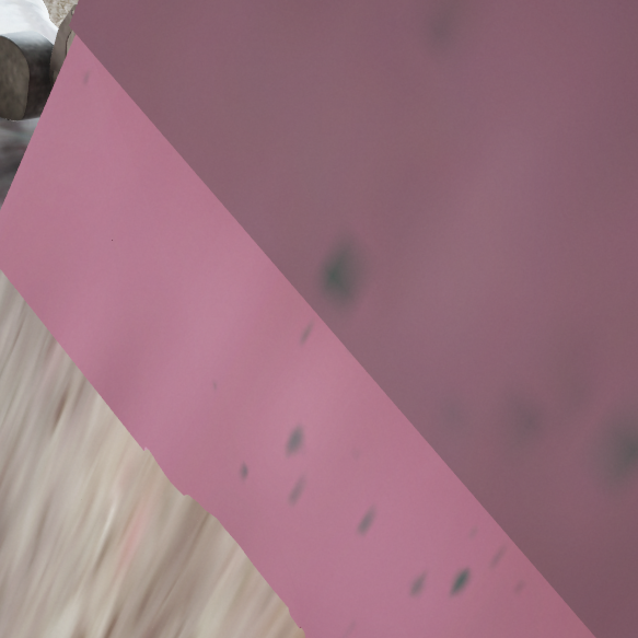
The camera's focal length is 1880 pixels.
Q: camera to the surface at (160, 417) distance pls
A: Roughly 1002 millimetres from the viewpoint.
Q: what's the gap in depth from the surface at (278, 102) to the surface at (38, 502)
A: Just about 256 millimetres.
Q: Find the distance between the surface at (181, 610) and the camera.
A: About 1058 millimetres.
